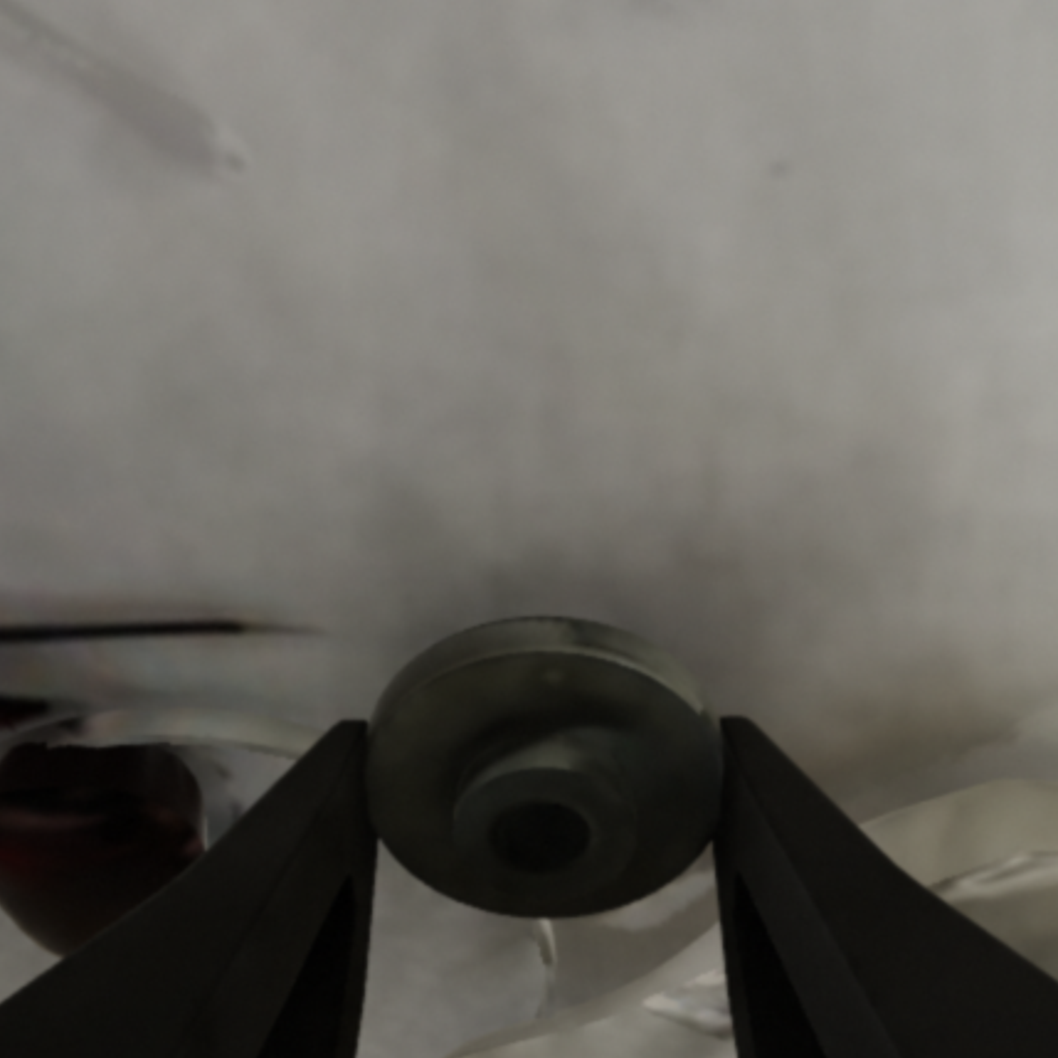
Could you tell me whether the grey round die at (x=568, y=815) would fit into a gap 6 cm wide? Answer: Yes.
